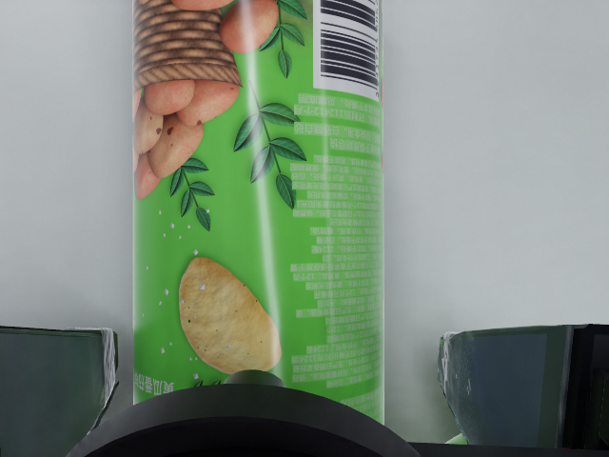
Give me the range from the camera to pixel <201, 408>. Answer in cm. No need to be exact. 8 cm
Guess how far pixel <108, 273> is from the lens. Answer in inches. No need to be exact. 9 in
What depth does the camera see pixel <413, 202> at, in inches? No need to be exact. 9 in
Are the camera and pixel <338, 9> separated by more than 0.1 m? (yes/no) yes
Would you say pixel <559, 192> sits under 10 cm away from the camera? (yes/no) no
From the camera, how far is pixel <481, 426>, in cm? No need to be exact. 16 cm
